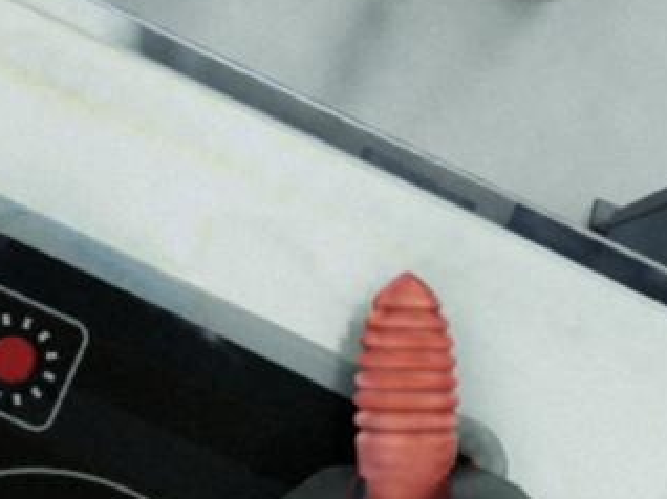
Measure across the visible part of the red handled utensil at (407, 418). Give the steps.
Actual size: about 2.3 cm
Opposite edges: (354, 418), (458, 418)
Size in the image = 458 - 354 = 104 px
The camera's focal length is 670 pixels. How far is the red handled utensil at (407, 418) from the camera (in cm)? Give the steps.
Depth = focal length * actual size / size in the image = 670 * 2.3 / 104 = 14.8 cm
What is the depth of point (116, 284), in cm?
16.4
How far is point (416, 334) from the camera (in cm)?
14.9
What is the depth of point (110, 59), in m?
0.166
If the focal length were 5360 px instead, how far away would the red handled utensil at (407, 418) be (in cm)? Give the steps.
Depth = focal length * actual size / size in the image = 5360 * 2.3 / 104 = 118.5 cm
